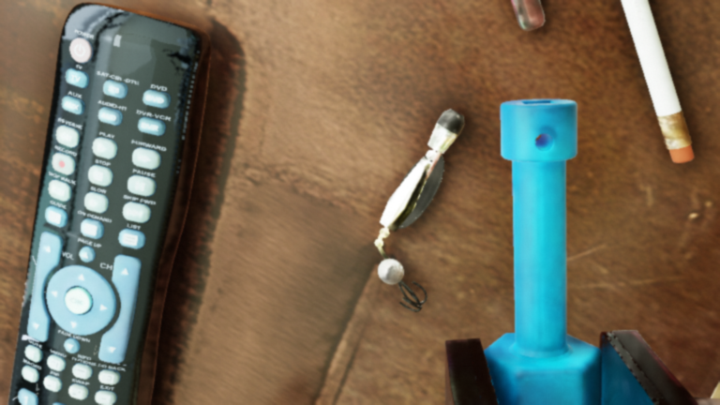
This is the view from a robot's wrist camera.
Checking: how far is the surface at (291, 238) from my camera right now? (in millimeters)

Its depth is about 303 mm.

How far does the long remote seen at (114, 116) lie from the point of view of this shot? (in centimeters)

27 cm.

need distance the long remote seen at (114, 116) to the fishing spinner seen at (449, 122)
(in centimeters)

Just about 11 cm.

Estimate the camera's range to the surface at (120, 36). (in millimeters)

Around 269 mm.

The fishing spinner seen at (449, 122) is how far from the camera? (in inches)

Looks like 11 in.

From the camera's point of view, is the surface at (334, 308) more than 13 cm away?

yes

